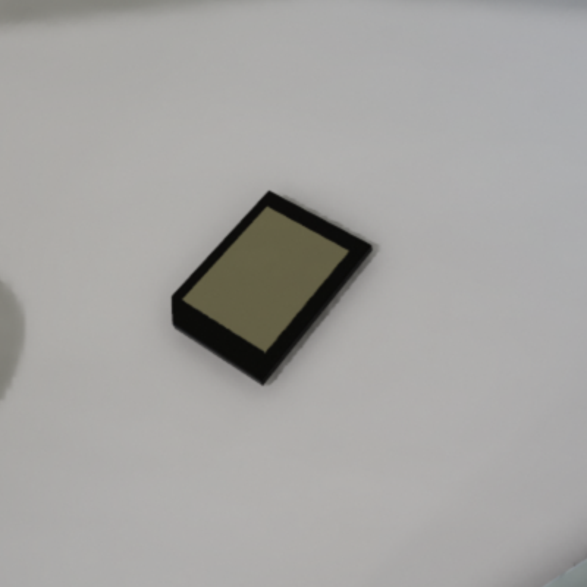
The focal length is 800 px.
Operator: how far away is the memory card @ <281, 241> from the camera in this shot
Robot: Roughly 14.6 cm
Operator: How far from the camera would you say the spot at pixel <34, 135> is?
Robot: Roughly 17.4 cm
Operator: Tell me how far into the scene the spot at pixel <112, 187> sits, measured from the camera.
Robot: Roughly 16.3 cm
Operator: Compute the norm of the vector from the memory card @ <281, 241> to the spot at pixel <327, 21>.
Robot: Roughly 6.2 cm
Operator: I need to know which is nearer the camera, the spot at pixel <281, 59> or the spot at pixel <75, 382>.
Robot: The spot at pixel <75, 382>
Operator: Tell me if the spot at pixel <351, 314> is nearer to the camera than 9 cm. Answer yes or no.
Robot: No
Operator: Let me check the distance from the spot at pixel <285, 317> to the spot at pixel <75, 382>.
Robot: Roughly 3.8 cm
